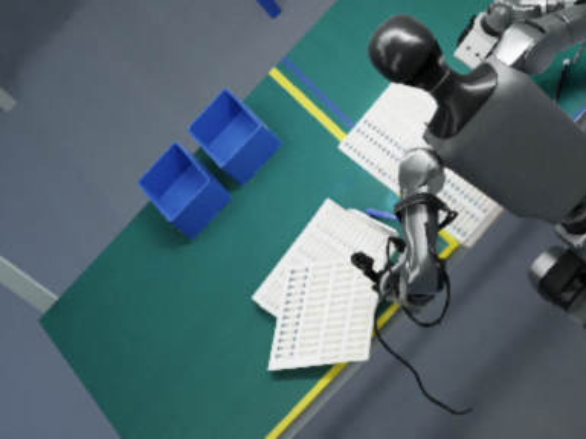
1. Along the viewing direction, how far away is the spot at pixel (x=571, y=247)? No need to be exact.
4.3 meters
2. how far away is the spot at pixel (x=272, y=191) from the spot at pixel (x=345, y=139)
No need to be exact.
0.2 meters
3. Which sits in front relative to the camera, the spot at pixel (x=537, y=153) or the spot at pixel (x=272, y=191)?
the spot at pixel (x=537, y=153)
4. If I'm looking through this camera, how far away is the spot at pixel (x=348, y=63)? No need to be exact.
4.9 meters
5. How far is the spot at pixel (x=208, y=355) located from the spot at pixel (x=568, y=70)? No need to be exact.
0.9 meters
